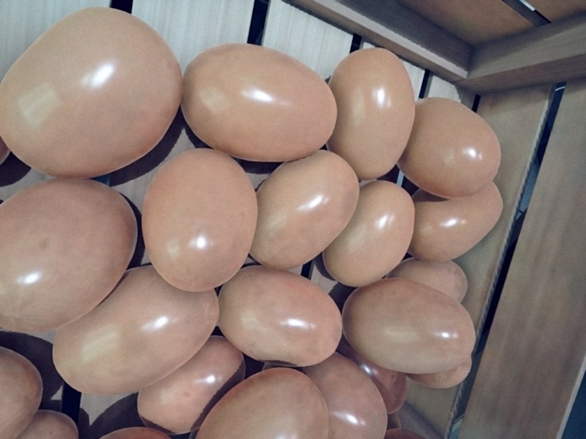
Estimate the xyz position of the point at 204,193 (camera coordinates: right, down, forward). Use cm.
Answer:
(-3.9, -1.2, 13.6)

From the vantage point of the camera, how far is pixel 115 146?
130 mm

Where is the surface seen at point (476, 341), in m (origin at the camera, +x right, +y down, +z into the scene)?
(0.154, 0.102, 0.259)

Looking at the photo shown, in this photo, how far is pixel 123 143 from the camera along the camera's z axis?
131 mm

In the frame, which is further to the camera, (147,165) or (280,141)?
(147,165)

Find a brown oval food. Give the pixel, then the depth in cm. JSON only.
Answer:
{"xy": [117, 79], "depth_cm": 11.8}

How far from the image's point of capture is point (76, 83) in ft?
0.371

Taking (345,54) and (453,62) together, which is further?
(453,62)

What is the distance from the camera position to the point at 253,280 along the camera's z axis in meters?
0.183

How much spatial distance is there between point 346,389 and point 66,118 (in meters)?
0.194

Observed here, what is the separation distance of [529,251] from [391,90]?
16.5 centimetres

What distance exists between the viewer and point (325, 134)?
16.5 centimetres

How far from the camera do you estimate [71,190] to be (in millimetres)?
130

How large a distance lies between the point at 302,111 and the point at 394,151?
7.1cm

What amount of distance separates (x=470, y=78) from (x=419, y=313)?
0.197 meters

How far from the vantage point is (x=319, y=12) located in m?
0.203

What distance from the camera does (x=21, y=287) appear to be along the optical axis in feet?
0.341

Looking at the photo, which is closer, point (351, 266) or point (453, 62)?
point (351, 266)
